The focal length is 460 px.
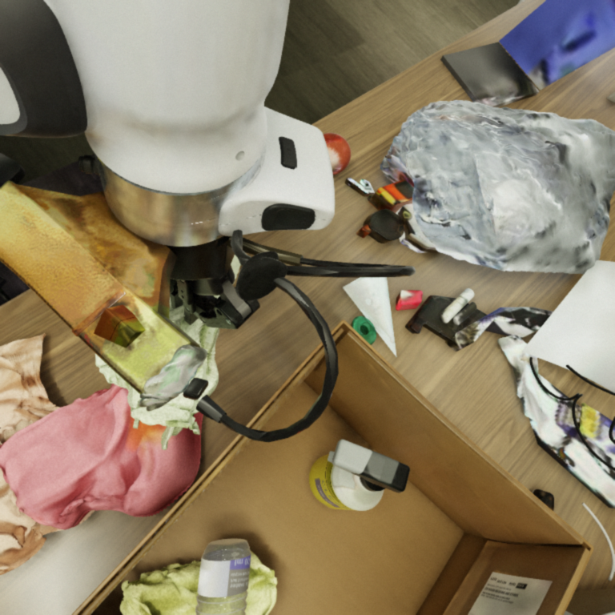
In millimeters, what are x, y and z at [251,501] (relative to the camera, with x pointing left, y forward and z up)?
(83, 674, -285)

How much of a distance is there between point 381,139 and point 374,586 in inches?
33.54

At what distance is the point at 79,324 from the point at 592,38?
1.26 m

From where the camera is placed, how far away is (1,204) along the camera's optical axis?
24.1 cm

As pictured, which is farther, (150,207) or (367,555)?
(367,555)

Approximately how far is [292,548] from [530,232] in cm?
61.7

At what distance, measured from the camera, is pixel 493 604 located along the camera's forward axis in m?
0.54

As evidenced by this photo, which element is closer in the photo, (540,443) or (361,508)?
(361,508)

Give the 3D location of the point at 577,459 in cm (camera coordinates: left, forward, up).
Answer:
(-46.9, 79.8, -26.4)

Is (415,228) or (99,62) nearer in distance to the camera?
(99,62)

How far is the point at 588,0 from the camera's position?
1008 millimetres

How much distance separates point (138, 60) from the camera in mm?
151

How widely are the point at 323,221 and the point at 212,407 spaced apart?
0.396 ft

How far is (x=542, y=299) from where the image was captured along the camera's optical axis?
94.1cm

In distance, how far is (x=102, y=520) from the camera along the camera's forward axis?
631mm

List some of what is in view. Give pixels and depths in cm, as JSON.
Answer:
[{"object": "crumpled plastic bag", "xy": [453, 157], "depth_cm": 74.1}, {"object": "white marker", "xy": [452, 310], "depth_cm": 84.2}, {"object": "clear plastic bottle", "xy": [227, 569], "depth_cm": 55.0}]

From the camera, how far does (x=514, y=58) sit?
120.3 centimetres

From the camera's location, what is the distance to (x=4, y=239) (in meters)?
0.24
